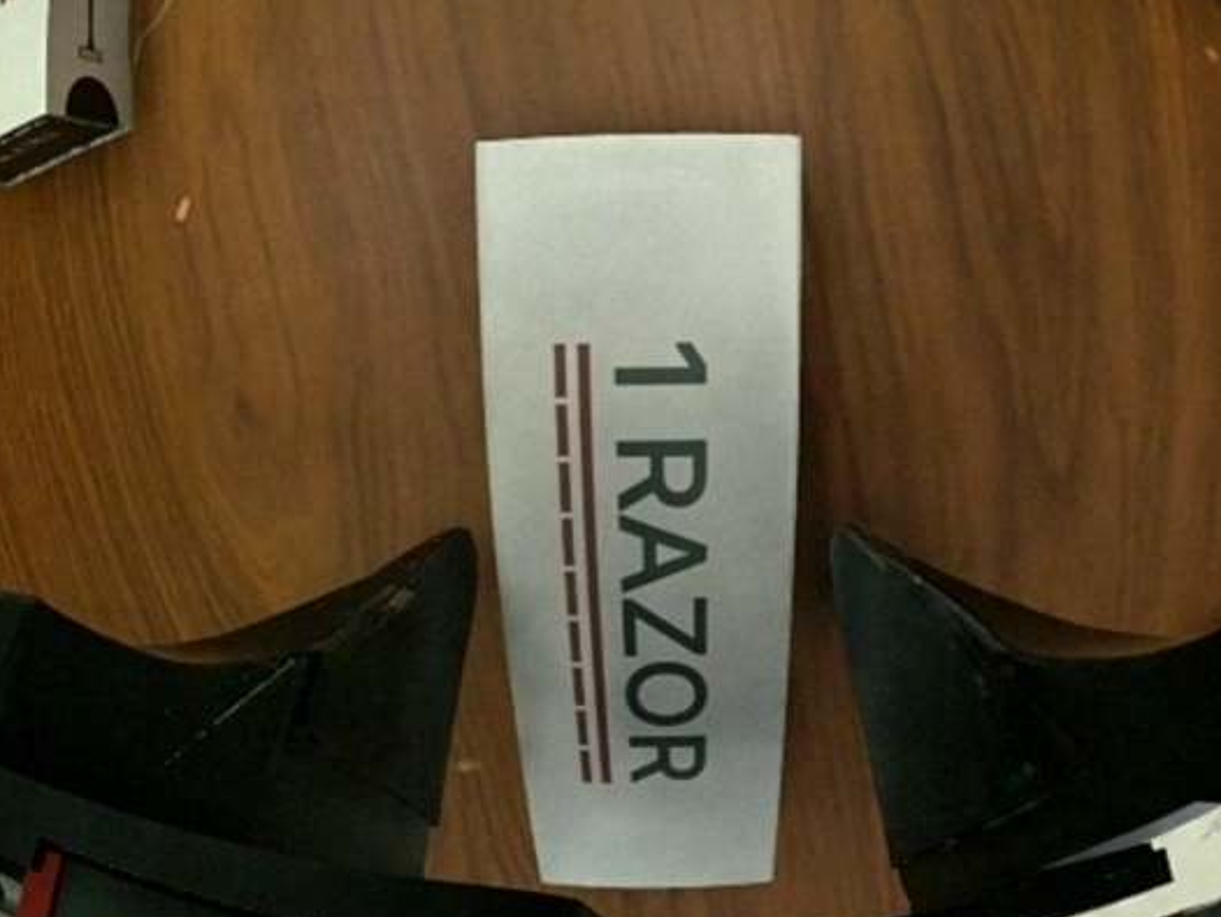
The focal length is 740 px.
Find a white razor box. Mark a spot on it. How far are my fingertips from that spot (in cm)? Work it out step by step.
Where the fingertips would meet: at (653, 523), depth ≈ 14.3 cm
White razor box: at (658, 625), depth ≈ 13.5 cm
Ahead = object depth - fingertip depth = 13.5 - 14.3 = -0.8 cm
Right of the fingertips ≈ 0.1 cm
Down from the fingertips ≈ 1.9 cm
Distance = √(ahead² + right² + down²) = √((-0.8)² + 0.1² + 1.9²) = 2.1 cm
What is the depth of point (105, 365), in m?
0.157
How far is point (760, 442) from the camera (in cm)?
13.0
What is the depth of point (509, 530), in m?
0.131
